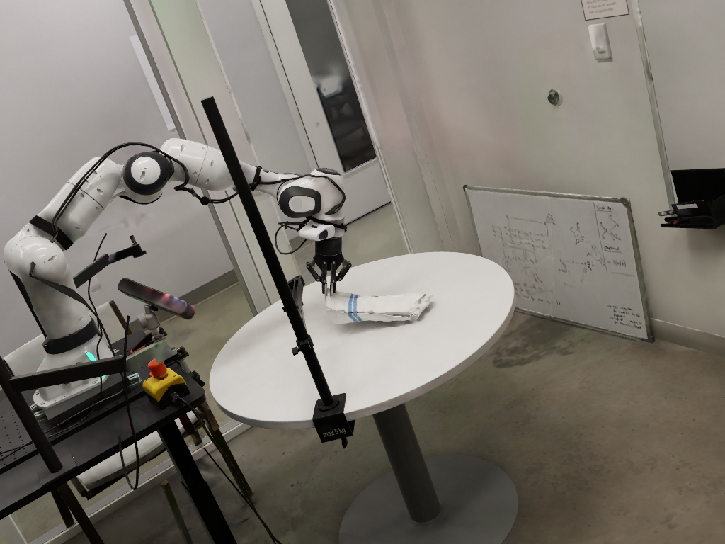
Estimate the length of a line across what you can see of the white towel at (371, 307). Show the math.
True span ≈ 27.0 cm
Edges: (325, 305), (423, 310)
Span in the image = √((423 - 325)² + (310 - 305)²) = 98 px
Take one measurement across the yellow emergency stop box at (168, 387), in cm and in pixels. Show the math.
True span ≈ 10.0 cm
Edges: (149, 399), (184, 379)
Span in the image = √((184 - 149)² + (399 - 379)²) = 40 px
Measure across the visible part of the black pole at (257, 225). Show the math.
True span ≈ 57.8 cm
Edges: (206, 97), (303, 340)
Span in the image = √((303 - 206)² + (340 - 97)²) = 262 px
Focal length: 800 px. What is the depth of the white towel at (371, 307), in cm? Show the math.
Distance from the camera = focal length × true span / span in the image = 800 × 27.0 / 98 = 220.4 cm
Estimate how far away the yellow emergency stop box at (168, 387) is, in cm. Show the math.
Distance from the camera = focal length × true span / span in the image = 800 × 10.0 / 40 = 200.0 cm
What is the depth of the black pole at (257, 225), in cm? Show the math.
Distance from the camera = focal length × true span / span in the image = 800 × 57.8 / 262 = 176.5 cm
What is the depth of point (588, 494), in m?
2.386
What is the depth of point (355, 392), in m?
1.939
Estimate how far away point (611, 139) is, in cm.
276.1
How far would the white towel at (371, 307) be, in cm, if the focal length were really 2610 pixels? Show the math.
Distance from the camera = focal length × true span / span in the image = 2610 × 27.0 / 98 = 719.1 cm
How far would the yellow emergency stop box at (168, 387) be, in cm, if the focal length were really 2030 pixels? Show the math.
Distance from the camera = focal length × true span / span in the image = 2030 × 10.0 / 40 = 507.5 cm
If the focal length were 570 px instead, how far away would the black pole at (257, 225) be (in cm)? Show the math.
Distance from the camera = focal length × true span / span in the image = 570 × 57.8 / 262 = 125.7 cm
